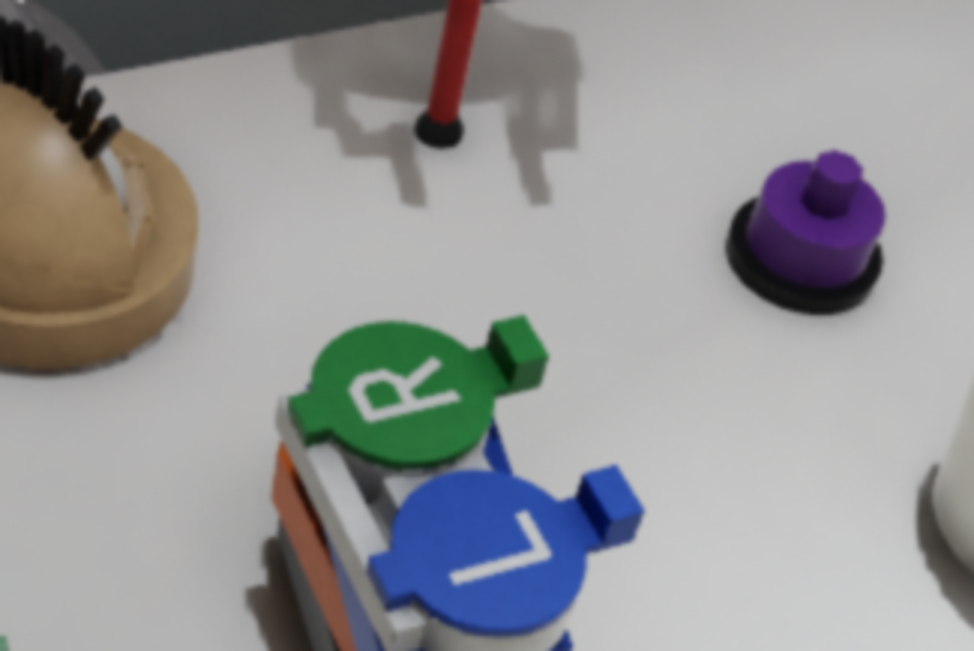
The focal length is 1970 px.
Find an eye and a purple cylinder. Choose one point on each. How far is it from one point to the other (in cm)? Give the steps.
Eye: at (1, 172), depth ≈ 53.3 cm
Purple cylinder: at (828, 250), depth ≈ 59.0 cm
Gap in the image plane ≈ 24.0 cm
Depth gap = 59.0 - 53.3 = 5.7 cm
Straight-line distance = sqrt(gap in the image plane^2 + depth gap^2) = sqrt(24.0^2 + 5.7^2) = 24.7 cm
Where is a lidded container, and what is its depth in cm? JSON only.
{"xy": [501, 544], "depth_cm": 43.9}
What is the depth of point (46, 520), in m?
0.526
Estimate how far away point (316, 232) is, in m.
0.608
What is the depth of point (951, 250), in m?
0.630
